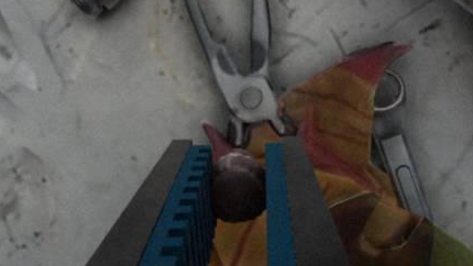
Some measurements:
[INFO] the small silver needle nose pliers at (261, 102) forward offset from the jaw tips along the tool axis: 87mm
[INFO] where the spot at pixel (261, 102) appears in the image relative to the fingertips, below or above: above
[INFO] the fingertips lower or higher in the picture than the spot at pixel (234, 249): higher
